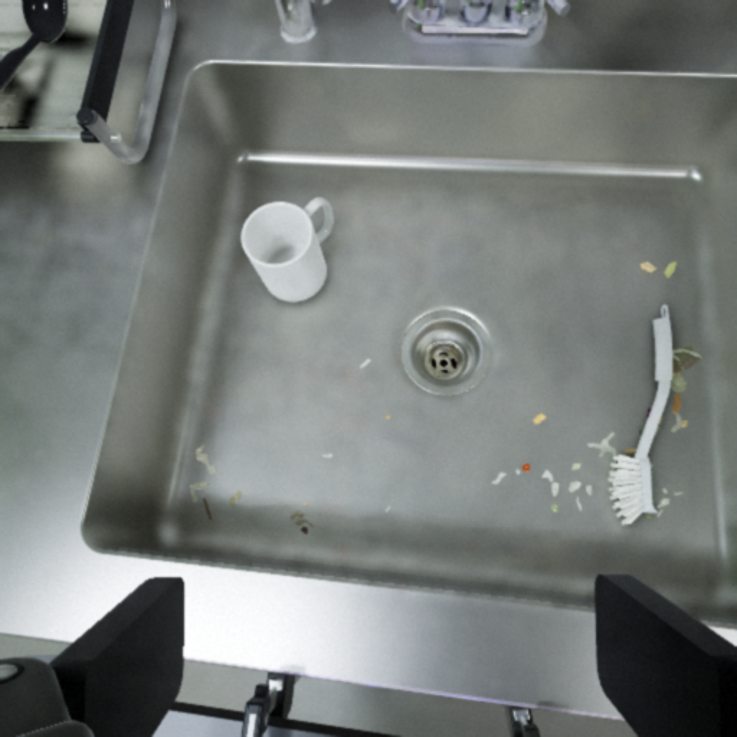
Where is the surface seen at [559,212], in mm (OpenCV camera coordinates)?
(251, -205, 721)

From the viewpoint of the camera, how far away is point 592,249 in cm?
70.4

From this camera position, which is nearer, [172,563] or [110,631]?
[110,631]

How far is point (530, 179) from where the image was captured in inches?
28.96

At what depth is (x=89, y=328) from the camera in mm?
539

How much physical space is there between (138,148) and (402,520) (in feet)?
1.62

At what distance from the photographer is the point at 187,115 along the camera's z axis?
0.62 metres

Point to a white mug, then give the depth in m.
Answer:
(267,231), 0.679 m

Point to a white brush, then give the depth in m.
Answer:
[635, 503], 0.599 m

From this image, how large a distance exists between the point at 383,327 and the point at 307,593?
35.0 centimetres

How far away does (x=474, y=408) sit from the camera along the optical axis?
66.3 cm

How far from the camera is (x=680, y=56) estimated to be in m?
0.58

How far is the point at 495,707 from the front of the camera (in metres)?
1.18

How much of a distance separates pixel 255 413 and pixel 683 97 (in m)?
0.60

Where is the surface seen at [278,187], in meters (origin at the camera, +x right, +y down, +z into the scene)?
(-0.125, -0.252, 0.764)

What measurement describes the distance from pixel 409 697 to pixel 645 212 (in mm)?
1080

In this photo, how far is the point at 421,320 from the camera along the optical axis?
2.304ft

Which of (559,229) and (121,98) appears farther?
(559,229)

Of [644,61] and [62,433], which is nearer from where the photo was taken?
[62,433]
